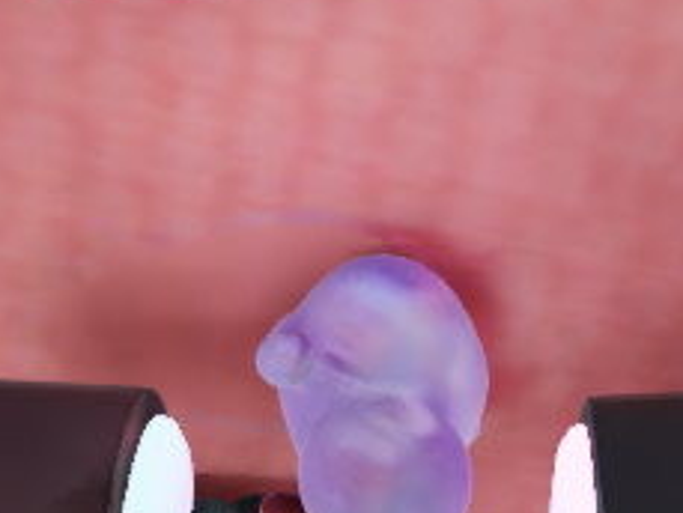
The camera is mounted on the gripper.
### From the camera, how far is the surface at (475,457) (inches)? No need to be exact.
7 inches

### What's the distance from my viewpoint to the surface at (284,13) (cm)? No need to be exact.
14 centimeters

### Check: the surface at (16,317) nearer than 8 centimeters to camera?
no

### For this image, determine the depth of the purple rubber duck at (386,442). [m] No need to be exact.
0.13 meters

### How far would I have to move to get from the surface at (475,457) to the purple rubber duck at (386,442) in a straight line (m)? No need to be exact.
0.04 meters

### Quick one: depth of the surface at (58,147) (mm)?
148 millimeters

